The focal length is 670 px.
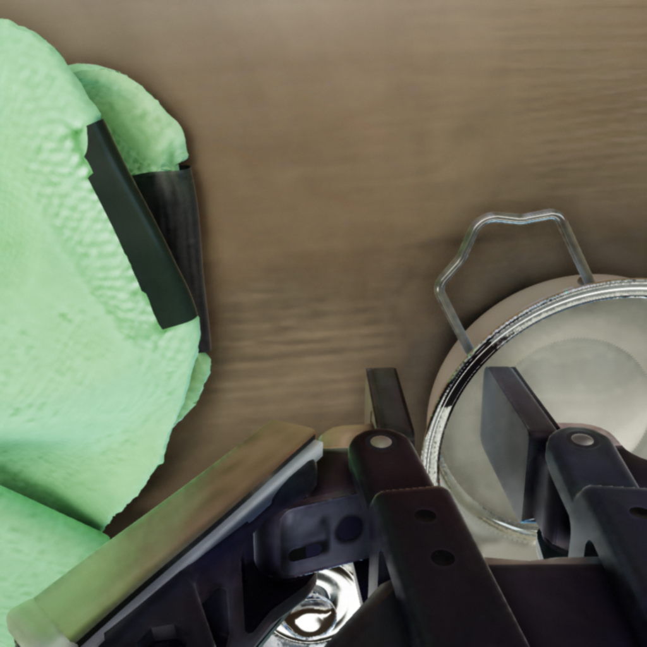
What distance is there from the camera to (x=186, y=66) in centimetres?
17.1

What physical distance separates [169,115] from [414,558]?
12.6cm

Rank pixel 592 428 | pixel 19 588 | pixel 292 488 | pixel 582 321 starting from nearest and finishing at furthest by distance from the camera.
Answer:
pixel 292 488
pixel 592 428
pixel 19 588
pixel 582 321

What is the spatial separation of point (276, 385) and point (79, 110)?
3.68 inches

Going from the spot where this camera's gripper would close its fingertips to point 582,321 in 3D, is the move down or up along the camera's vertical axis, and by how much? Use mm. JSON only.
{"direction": "up", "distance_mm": 20}

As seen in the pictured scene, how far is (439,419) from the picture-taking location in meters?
0.170

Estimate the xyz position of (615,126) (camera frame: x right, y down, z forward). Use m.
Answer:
(0.077, -0.052, 0.177)

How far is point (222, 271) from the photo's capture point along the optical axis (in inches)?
7.43

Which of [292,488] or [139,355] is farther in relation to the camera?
[139,355]

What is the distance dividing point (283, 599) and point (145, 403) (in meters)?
0.068

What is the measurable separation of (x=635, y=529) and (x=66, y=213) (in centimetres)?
12.5

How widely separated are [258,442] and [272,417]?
8.7 centimetres

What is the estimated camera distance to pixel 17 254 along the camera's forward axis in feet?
0.510

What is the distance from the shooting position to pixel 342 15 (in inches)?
6.61

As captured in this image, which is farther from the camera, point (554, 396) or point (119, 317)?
point (554, 396)

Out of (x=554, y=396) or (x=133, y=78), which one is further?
(x=554, y=396)

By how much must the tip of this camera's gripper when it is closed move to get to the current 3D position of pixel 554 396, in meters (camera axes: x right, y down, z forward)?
(0.040, 0.002, 0.029)

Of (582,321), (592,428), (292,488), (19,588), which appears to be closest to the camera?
(292,488)

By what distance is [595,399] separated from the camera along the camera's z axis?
0.201m

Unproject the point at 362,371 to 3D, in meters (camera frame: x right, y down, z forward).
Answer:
(0.012, 0.014, 0.199)

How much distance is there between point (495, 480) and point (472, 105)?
11.2 centimetres

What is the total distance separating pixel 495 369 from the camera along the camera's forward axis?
0.537 feet

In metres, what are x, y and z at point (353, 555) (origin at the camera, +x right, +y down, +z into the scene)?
(0.006, 0.043, 0.124)

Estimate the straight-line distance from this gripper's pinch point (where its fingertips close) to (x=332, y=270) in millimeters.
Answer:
47

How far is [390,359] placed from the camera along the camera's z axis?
0.198 metres

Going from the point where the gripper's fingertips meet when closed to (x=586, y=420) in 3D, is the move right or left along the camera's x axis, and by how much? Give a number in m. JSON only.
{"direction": "right", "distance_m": 0.051}

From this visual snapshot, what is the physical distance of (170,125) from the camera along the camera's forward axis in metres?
0.168
